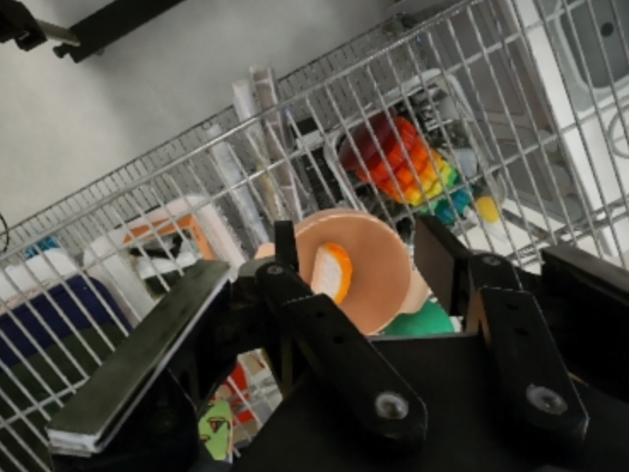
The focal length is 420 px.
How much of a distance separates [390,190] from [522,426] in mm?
768

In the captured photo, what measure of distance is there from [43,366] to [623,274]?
3.063 feet

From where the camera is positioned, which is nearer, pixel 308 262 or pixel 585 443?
pixel 585 443

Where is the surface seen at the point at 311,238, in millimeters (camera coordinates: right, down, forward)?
(-6, -1, 402)

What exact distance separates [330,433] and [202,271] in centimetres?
5.6

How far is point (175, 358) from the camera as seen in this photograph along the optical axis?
0.090 m

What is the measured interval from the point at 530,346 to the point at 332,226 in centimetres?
31.6

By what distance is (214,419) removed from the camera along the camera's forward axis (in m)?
0.424

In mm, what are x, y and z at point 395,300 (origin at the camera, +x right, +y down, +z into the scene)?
(70, 54, 389)

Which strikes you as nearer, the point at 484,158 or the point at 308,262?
the point at 308,262

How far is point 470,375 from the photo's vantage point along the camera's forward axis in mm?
89

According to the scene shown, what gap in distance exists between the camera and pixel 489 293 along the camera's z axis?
0.341ft

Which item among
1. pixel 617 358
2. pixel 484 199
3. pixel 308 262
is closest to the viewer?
pixel 617 358

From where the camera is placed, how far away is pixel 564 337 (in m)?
0.126

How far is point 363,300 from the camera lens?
16.37 inches

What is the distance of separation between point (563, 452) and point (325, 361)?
3.9 cm

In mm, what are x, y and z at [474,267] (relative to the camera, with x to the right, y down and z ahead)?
(44, 8, 123)

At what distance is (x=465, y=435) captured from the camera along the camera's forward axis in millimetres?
76

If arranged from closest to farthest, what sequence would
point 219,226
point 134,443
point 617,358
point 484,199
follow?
point 134,443, point 617,358, point 219,226, point 484,199

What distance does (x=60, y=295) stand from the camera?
75.0 cm

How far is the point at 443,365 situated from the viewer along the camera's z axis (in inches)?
3.62

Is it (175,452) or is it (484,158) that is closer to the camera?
(175,452)
